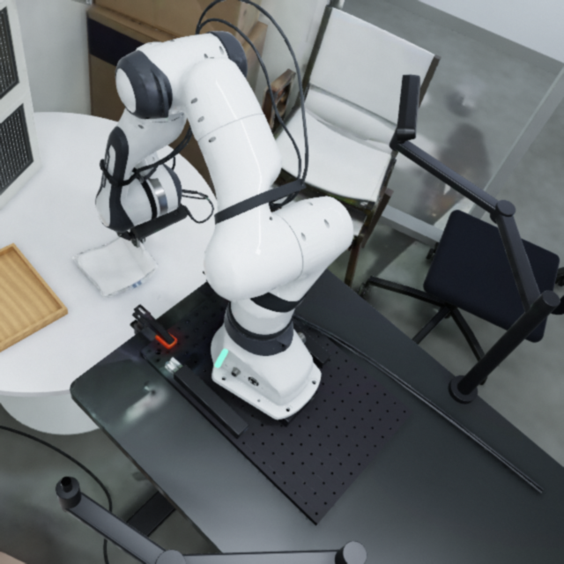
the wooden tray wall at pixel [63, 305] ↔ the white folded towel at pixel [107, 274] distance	0.14 m
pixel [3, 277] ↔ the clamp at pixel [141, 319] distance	0.52 m
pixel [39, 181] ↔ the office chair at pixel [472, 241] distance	1.49 m
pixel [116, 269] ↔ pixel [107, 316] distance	0.13 m
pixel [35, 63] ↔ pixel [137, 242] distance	0.91 m
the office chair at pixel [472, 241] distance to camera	2.37 m
